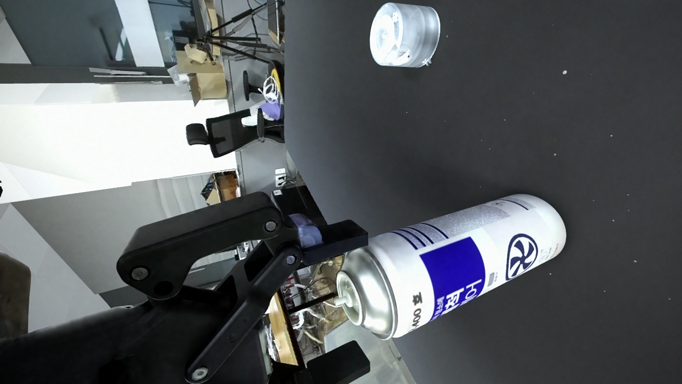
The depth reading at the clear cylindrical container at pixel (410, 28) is 258 millimeters.
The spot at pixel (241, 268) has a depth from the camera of 130 millimeters.
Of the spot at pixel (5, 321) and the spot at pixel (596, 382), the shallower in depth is the spot at pixel (5, 321).
